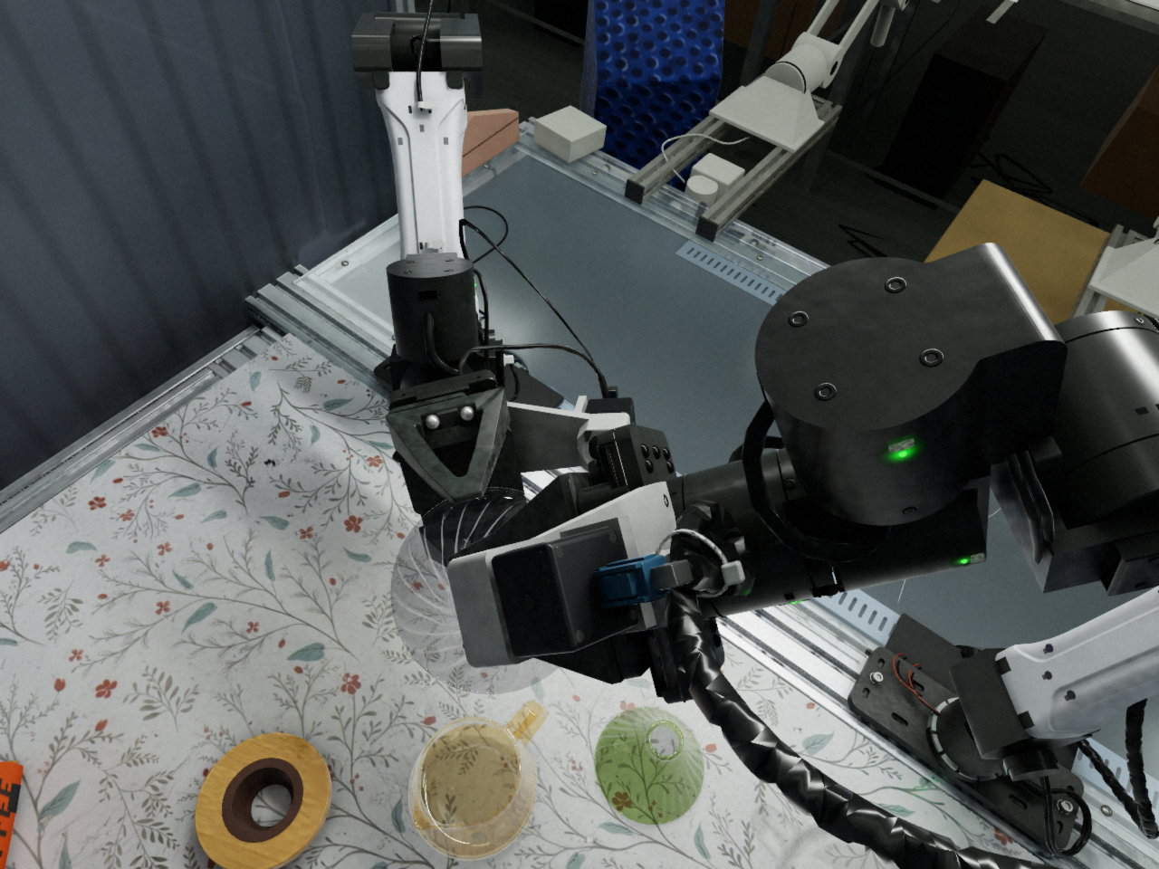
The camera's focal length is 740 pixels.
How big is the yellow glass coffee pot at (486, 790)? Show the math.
Real size ≈ 10.8 cm
Opposite edges: (462, 860), (483, 716)
Size in pixels = √((483 - 462)² + (860 - 716)²) = 146 px
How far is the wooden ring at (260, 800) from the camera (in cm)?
55.9
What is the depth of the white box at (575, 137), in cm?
113.2
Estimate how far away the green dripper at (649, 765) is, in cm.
63.7
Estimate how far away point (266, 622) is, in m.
0.691
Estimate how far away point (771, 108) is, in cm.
118.4
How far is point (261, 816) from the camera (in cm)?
59.8
